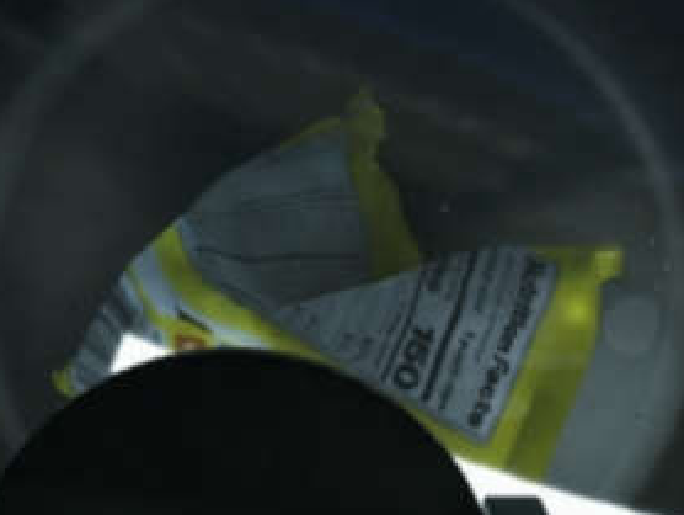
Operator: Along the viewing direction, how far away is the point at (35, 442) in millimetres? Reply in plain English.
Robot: It's roughly 90 millimeters from the lens.
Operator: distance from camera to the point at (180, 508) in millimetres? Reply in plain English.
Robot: 89 millimeters or so.
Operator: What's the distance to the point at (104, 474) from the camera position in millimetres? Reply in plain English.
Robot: It's roughly 90 millimeters from the lens.
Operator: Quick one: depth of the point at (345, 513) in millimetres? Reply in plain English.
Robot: Looks like 89 millimeters.
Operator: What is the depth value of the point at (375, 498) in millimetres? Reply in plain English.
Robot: It's roughly 89 millimeters from the lens.
